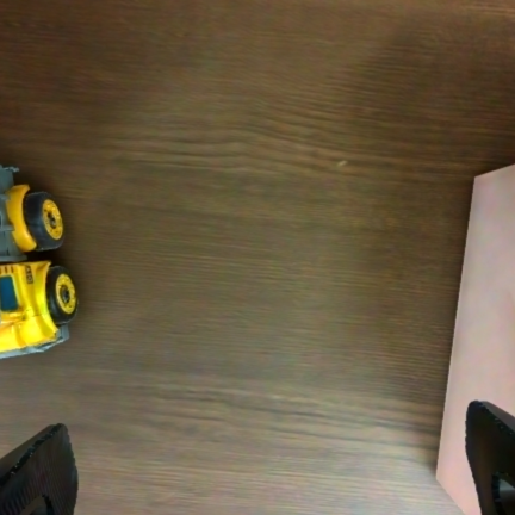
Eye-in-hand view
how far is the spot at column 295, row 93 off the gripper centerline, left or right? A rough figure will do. right 1 in
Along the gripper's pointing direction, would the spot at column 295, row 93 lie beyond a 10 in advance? no
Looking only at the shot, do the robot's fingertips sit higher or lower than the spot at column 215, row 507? higher
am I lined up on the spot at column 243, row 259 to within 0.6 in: no
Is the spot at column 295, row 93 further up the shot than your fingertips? yes
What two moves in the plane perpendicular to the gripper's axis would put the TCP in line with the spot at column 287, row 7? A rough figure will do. right 1 in; up 4 in
